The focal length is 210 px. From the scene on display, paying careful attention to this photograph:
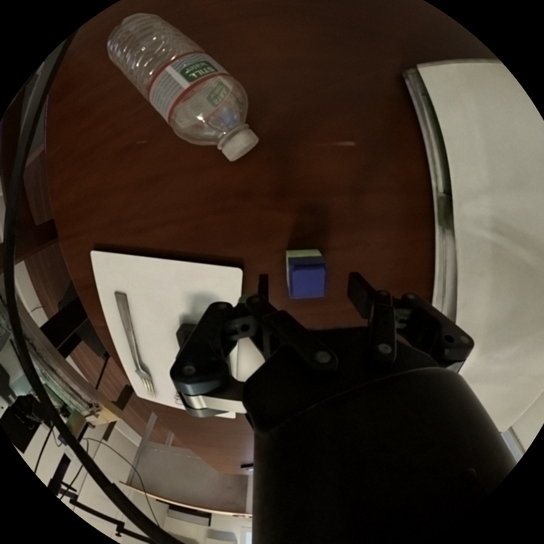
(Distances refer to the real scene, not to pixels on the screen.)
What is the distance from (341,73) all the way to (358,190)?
0.409 feet

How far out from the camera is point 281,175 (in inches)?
7.15

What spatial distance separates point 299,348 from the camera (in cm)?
7.6

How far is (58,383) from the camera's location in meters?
0.271

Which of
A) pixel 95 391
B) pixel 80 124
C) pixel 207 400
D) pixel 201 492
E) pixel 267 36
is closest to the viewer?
pixel 207 400

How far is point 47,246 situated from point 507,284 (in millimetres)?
601

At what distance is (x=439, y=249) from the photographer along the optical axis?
0.651 ft

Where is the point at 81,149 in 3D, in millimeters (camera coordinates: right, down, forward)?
(-229, -147, 155)

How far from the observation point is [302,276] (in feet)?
0.567

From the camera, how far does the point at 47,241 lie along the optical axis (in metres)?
0.194

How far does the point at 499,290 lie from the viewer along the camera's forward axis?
0.127 metres

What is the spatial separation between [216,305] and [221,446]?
530 millimetres

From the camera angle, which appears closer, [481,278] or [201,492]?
[481,278]

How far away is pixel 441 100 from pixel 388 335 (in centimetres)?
20.3

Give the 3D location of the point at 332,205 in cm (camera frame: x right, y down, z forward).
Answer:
(5.8, -6.3, 19.2)

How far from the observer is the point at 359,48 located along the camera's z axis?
0.394ft

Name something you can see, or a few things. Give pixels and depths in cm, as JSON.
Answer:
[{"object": "clear plastic bottle", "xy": [169, 68], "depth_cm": 8.8}, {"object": "silver fork", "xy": [123, 307], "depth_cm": 22.7}]
